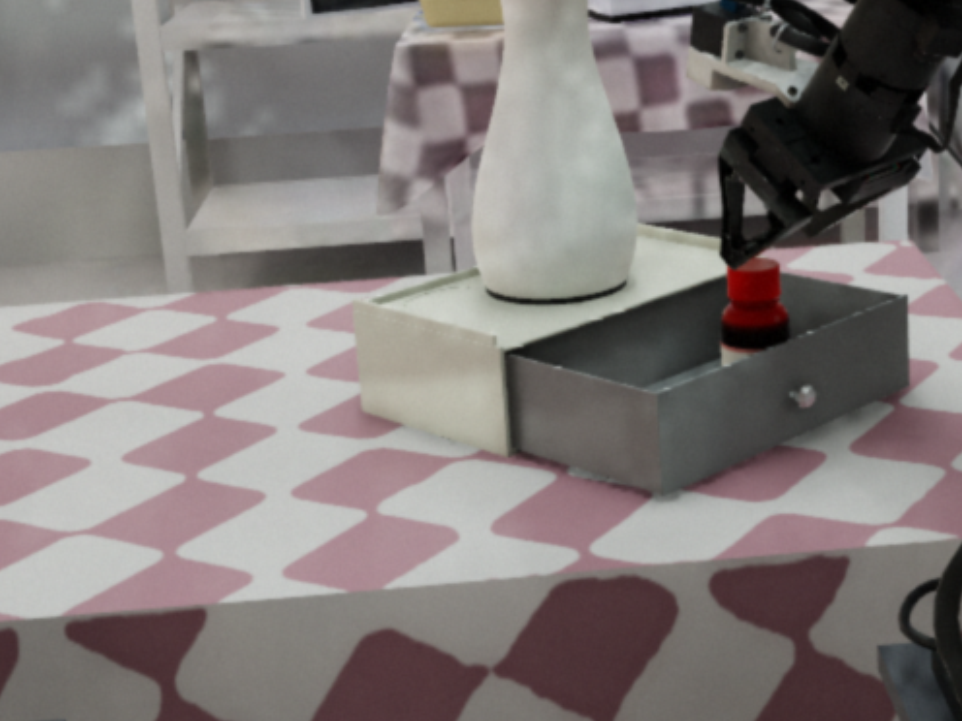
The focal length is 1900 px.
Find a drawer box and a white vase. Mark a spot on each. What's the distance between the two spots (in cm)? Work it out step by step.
Drawer box: at (493, 367), depth ≈ 112.6 cm
White vase: at (542, 150), depth ≈ 118.0 cm
Gap in the image plane ≈ 13.4 cm
Depth gap = 118.0 - 112.6 = 5.4 cm
Total distance = √(gap in the image plane² + depth gap²) = √(13.4² + 5.4²) = 14.4 cm
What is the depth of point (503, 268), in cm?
120.1
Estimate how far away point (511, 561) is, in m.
0.993
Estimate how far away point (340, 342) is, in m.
1.381
